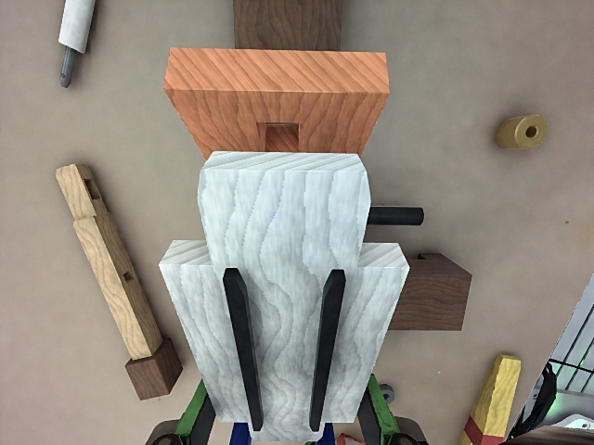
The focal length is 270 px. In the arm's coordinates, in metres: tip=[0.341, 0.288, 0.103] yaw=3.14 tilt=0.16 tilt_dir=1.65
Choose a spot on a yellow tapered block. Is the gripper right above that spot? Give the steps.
Yellow tapered block: at (494, 416)
Where the gripper would land: (289, 314)
Offset right in the image ≈ 0.220 m
Offset up in the image ≈ -0.147 m
Image right, in the arm's axes = (cos(yaw), sin(yaw)) = (cos(3.14), sin(3.14)) = (-1.000, 0.002)
Image up, in the arm's axes = (-sin(yaw), cos(yaw)) = (-0.002, -1.000)
Move = offset right × image right + offset up × image up = 0.220 × (-1.000, 0.002) + (-0.147) × (-0.002, -1.000) = (-0.220, 0.147) m
Goal = tip + move = (0.341, 0.288) + (-0.220, 0.147) = (0.121, 0.435) m
Length of the move = √((-0.220)² + 0.147²) = 0.265 m
Lined up (within 0.02 m)? 0.265 ≥ 0.02, so no
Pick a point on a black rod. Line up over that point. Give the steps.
Black rod: at (380, 216)
Where the gripper would land: (289, 314)
Offset right in the image ≈ 0.073 m
Offset up in the image ≈ 0.081 m
Image right, in the arm's axes = (cos(yaw), sin(yaw)) = (cos(3.14), sin(3.14)) = (-1.000, 0.002)
Image up, in the arm's axes = (-sin(yaw), cos(yaw)) = (-0.002, -1.000)
Move = offset right × image right + offset up × image up = 0.073 × (-1.000, 0.002) + 0.081 × (-0.002, -1.000) = (-0.073, -0.081) m
Goal = tip + move = (0.341, 0.288) + (-0.073, -0.081) = (0.268, 0.207) m
Length of the move = √((-0.073)² + (-0.081)²) = 0.109 m
Lined up before the move (within 0.02 m)? 0.109 ≥ 0.02, so no
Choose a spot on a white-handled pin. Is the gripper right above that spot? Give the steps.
White-handled pin: at (70, 26)
Where the gripper would land: (289, 314)
Offset right in the image ≈ -0.161 m
Offset up in the image ≈ 0.221 m
Image right, in the arm's axes = (cos(yaw), sin(yaw)) = (cos(3.14), sin(3.14)) = (-1.000, 0.002)
Image up, in the arm's axes = (-sin(yaw), cos(yaw)) = (-0.002, -1.000)
Move = offset right × image right + offset up × image up = -0.161 × (-1.000, 0.002) + 0.221 × (-0.002, -1.000) = (0.161, -0.221) m
Goal = tip + move = (0.341, 0.288) + (0.161, -0.221) = (0.502, 0.067) m
Length of the move = √(0.161² + (-0.221)²) = 0.273 m
Lined up (within 0.02 m)? 0.273 ≥ 0.02, so no
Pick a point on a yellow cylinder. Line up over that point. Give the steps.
Yellow cylinder: at (524, 135)
Where the gripper would land: (289, 314)
Offset right in the image ≈ 0.187 m
Offset up in the image ≈ 0.143 m
Image right, in the arm's axes = (cos(yaw), sin(yaw)) = (cos(3.14), sin(3.14)) = (-1.000, 0.002)
Image up, in the arm's axes = (-sin(yaw), cos(yaw)) = (-0.002, -1.000)
Move = offset right × image right + offset up × image up = 0.187 × (-1.000, 0.002) + 0.143 × (-0.002, -1.000) = (-0.187, -0.143) m
Goal = tip + move = (0.341, 0.288) + (-0.187, -0.143) = (0.154, 0.145) m
Length of the move = √((-0.187)² + (-0.143)²) = 0.235 m
Lined up before the move (within 0.02 m)? 0.235 ≥ 0.02, so no
